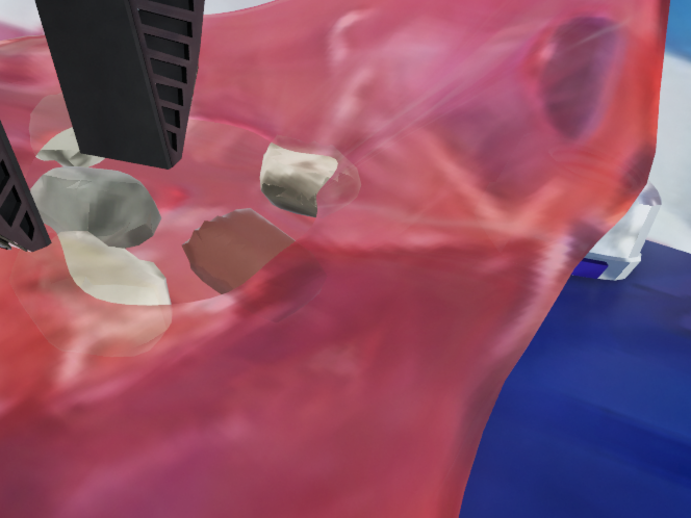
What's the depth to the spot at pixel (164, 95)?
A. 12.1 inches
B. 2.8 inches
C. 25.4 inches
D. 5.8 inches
D
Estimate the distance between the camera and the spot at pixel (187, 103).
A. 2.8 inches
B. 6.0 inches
B
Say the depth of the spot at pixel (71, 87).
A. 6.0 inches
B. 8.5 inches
A
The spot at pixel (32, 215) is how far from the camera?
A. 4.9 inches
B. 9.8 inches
A
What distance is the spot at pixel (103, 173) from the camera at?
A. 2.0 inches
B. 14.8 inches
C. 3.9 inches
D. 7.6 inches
D
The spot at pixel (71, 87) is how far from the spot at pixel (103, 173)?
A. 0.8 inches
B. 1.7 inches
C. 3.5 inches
B
